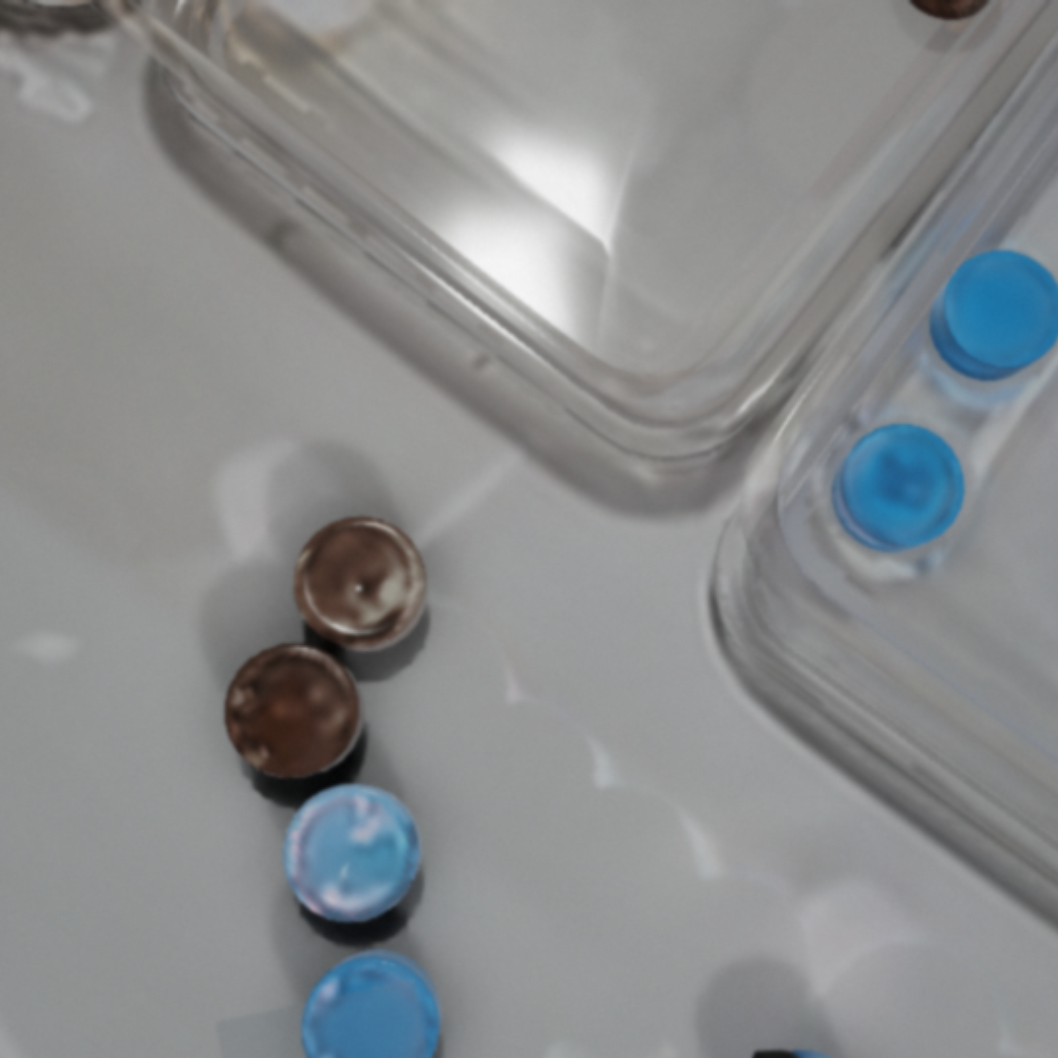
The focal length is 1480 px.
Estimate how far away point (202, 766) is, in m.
0.23
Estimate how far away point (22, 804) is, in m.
0.23
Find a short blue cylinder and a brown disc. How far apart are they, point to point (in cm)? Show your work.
Short blue cylinder: pixel (983, 318), depth ≈ 22.8 cm
Brown disc: pixel (297, 717), depth ≈ 21.6 cm
Gap in the image plane ≈ 12.0 cm
Depth gap = 22.8 - 21.6 = 1.2 cm
Straight-line distance = √(gap in the image plane² + depth gap²) = √(12.0² + 1.2²) = 12.1 cm
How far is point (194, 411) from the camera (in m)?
0.23
